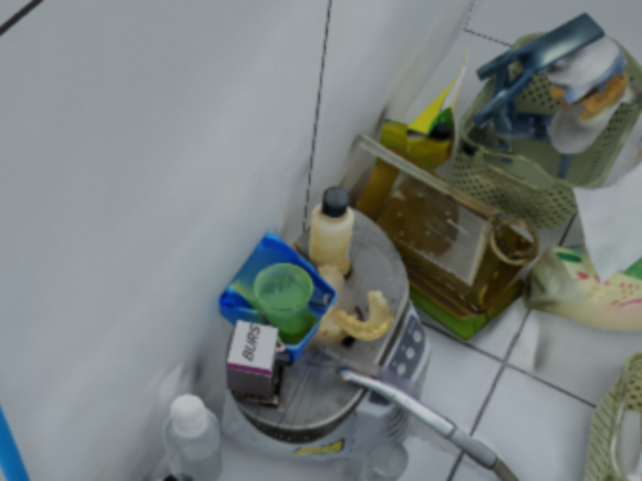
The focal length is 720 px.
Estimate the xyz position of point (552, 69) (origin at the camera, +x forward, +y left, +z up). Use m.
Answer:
(0.670, -0.195, 0.144)

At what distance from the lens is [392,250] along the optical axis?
0.57 metres

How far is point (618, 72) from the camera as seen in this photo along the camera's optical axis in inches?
26.70

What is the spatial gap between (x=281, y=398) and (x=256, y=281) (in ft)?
0.27

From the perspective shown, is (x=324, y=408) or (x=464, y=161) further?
(x=464, y=161)

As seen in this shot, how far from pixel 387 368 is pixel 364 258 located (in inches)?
3.56

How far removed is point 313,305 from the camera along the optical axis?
1.667 ft

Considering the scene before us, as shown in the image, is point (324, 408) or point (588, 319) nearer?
point (324, 408)

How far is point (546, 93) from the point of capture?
80.8cm

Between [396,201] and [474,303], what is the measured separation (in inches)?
4.18

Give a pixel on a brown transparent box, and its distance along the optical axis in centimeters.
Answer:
[461,247], 61.1 centimeters

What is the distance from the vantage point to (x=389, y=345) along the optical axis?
0.52 meters

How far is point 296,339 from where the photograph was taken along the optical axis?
49.0cm

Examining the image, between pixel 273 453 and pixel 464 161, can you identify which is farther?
pixel 464 161

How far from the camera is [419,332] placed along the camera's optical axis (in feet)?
1.81

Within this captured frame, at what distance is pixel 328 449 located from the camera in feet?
1.68

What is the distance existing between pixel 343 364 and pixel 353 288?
0.249 feet

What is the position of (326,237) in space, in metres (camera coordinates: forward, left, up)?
(0.522, -0.003, 0.001)
